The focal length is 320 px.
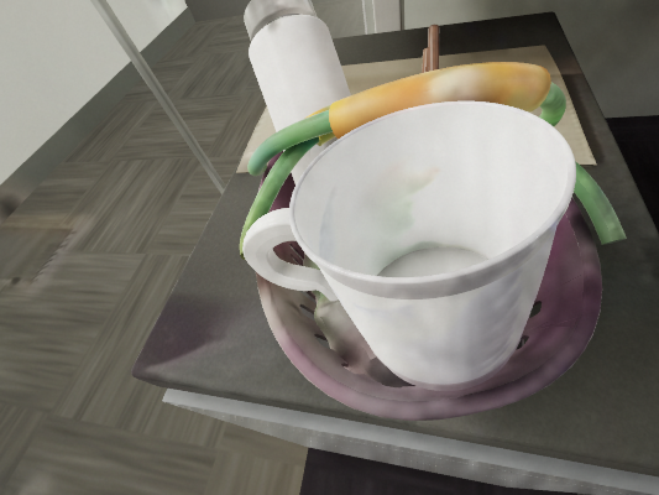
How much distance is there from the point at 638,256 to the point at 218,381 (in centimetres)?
31.3

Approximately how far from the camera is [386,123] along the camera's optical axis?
0.11 meters

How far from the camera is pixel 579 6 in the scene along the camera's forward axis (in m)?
0.84

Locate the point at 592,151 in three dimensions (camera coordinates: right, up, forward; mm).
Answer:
(239, 87, 284)

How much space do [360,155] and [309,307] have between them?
4.19 inches

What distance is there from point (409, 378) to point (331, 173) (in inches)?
3.17

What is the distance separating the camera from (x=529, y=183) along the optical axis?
0.317 feet

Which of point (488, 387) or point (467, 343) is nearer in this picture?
point (467, 343)

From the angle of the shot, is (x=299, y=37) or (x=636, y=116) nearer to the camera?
(x=299, y=37)

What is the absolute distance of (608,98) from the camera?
1011 mm

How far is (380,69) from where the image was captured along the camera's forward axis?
0.44 metres

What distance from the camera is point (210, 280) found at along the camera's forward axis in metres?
0.29

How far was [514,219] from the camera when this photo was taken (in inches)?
4.43

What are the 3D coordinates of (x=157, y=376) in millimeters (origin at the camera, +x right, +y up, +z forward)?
(-130, -98, 249)

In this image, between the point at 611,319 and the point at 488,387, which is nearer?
the point at 488,387

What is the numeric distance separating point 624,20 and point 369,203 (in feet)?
3.99

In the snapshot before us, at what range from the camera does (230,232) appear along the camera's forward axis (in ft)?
1.05

